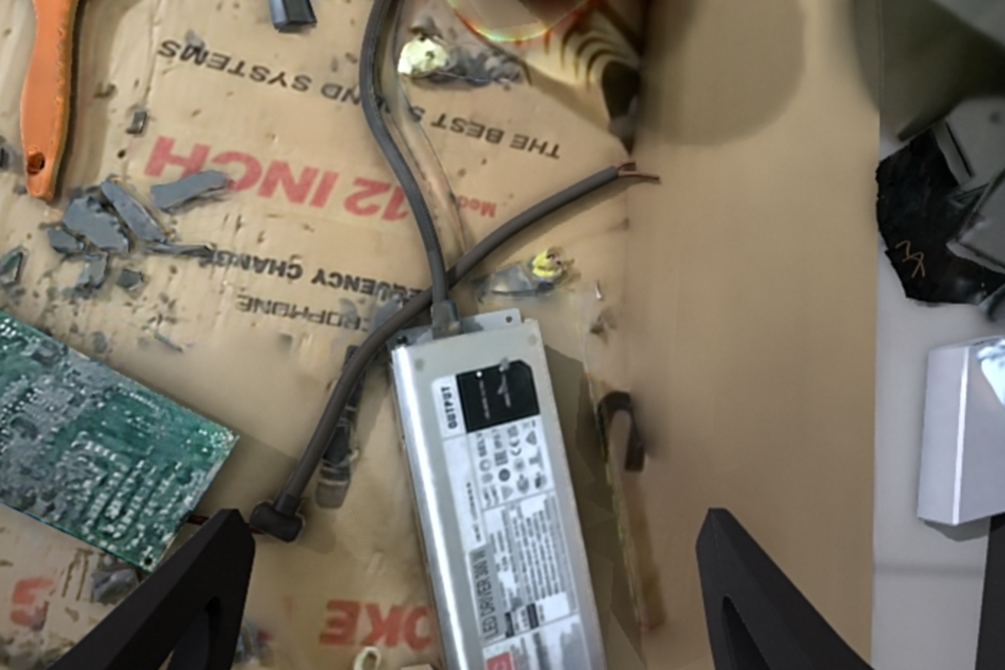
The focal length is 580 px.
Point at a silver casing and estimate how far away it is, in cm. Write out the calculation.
Location: (984, 441)
Opposite edges: (964, 524), (971, 340)
Span in the image = sqrt((971 - 964)^2 + (524 - 340)^2) = 184 px
Physical span ≈ 12.1 cm
Depth = focal length * physical span / span in the image = 580 * 12.1 / 184 = 38.1 cm
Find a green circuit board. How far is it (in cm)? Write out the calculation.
Location: (129, 477)
Opposite edges: (18, 511), (96, 361)
Span in the image = sqrt((96 - 18)^2 + (511 - 361)^2) = 169 px
Physical span ≈ 7.2 cm
Depth = focal length * physical span / span in the image = 580 * 7.2 / 169 = 24.7 cm
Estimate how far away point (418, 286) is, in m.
0.334
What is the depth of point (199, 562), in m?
0.096
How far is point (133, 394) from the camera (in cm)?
26.9
